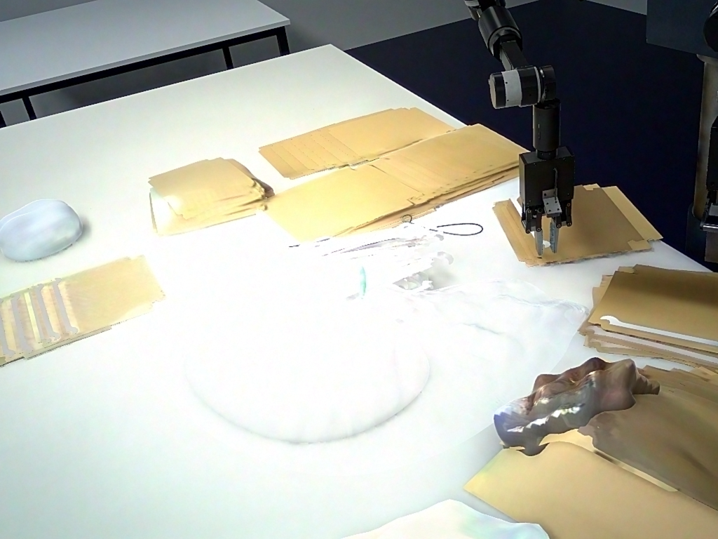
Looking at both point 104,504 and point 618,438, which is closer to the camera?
point 618,438

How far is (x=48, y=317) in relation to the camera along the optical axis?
1.661 m

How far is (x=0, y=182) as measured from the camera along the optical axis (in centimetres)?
243.3

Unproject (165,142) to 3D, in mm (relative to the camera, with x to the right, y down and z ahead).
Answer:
(-624, -408, 2513)

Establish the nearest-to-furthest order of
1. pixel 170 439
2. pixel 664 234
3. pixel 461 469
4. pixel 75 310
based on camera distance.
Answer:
1. pixel 461 469
2. pixel 170 439
3. pixel 75 310
4. pixel 664 234

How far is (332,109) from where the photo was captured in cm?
254.0

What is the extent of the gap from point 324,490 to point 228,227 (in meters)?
0.935

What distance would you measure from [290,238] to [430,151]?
1.644 feet

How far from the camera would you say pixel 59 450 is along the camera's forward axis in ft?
4.255

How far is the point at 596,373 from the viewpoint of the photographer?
3.408ft

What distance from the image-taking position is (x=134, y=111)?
9.372ft

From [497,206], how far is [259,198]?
2.013 ft

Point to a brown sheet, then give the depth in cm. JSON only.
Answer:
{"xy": [689, 313], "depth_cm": 133.5}

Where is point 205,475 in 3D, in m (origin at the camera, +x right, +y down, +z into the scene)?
(-0.235, 0.315, 1.194)

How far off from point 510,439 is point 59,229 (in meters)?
1.315

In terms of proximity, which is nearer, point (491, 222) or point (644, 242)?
point (644, 242)

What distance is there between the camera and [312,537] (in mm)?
1062

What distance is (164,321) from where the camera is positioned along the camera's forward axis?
159.2 centimetres
